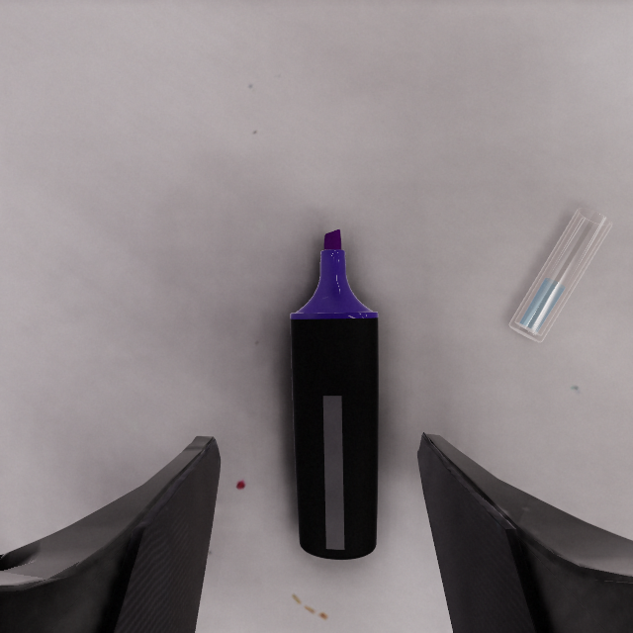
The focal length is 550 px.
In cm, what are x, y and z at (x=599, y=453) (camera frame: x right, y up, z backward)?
(8.7, -4.2, -17.0)

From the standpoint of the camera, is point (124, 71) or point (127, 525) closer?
point (127, 525)

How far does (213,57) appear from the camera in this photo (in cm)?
18.9

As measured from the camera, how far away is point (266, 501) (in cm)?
18.5

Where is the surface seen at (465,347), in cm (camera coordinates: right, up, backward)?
(4.7, -1.0, -17.6)

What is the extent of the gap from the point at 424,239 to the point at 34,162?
0.14 meters

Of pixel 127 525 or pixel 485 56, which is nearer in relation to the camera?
pixel 127 525

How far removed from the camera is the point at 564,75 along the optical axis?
17.3 cm

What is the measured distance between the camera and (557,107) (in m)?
0.17

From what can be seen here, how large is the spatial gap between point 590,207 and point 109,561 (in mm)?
163

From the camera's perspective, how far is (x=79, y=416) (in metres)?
0.19

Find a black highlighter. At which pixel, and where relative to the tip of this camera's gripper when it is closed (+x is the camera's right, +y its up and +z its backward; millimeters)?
(339, 484), offset (7, -22, -26)

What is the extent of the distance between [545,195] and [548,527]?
0.12m

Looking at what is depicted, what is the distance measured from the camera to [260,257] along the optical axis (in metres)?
0.19

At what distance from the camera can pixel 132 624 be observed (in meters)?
0.08

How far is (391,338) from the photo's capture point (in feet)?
0.59

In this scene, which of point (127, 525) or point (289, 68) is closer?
point (127, 525)

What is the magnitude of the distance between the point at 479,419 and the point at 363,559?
5.9cm
